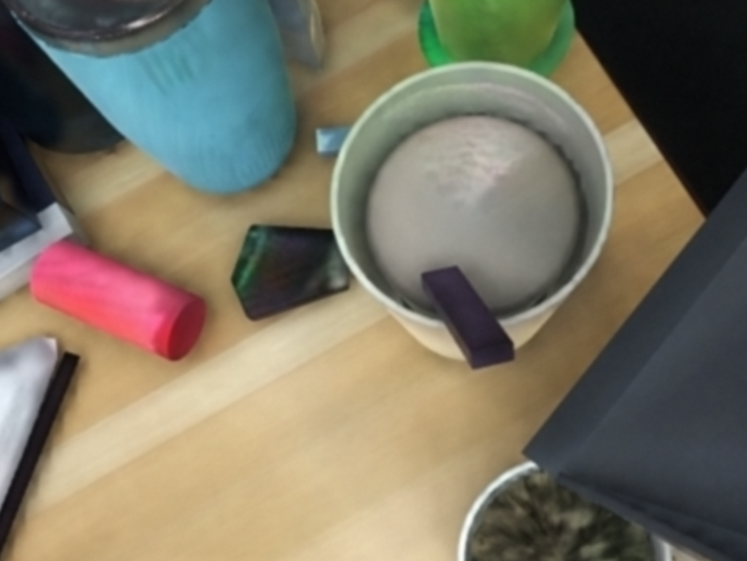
[request] Pick the farther one: the dark purple bar or the light blue tumbler located at x=239, y=99.
[reply] The light blue tumbler
[request] What's the actual width across the pink roll located at x=129, y=296?
[reply] 1.4 inches
[request] How long would the pink roll located at x=129, y=296 be if I held it up to a ruler?
[reply] 3.4 inches
[request] camera to the pink roll located at x=129, y=296 distance pls
[reply] 14.7 inches
[request] Estimate how far the light blue tumbler located at x=239, y=99 lies from the dark purple bar located at x=466, y=323 in the physical scene.
[reply] 6.0 inches
